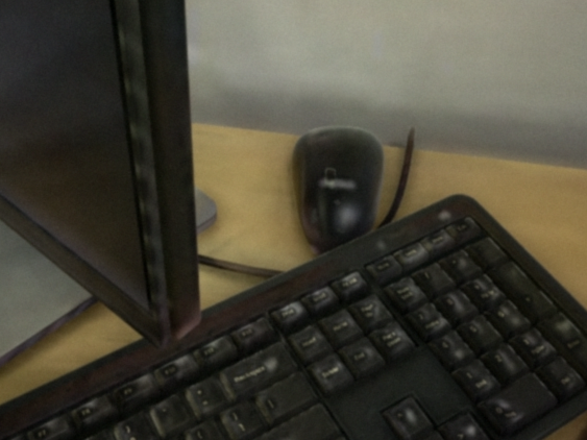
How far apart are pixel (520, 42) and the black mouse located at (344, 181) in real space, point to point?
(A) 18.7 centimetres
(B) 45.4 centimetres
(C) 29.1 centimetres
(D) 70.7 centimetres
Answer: A
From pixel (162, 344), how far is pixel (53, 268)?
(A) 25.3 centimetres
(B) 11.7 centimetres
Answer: A
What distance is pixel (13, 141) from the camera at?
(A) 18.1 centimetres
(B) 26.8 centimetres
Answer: A
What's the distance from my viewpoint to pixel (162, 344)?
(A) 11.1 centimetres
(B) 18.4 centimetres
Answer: B
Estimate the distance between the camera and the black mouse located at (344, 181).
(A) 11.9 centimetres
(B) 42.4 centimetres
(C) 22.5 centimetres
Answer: B
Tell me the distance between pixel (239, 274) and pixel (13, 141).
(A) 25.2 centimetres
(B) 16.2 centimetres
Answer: A
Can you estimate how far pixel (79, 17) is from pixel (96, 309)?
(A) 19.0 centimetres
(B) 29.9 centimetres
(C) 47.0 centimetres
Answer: B
